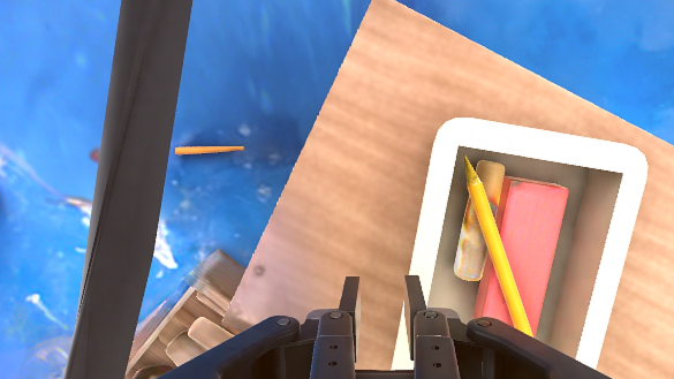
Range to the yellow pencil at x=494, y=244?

23.0 centimeters

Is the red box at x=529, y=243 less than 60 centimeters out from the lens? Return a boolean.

true

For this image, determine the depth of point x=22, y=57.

48.3 centimeters

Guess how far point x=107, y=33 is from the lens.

47.0 centimeters

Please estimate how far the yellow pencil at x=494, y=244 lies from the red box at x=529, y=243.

2.3 centimeters

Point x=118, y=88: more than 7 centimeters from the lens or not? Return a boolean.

false

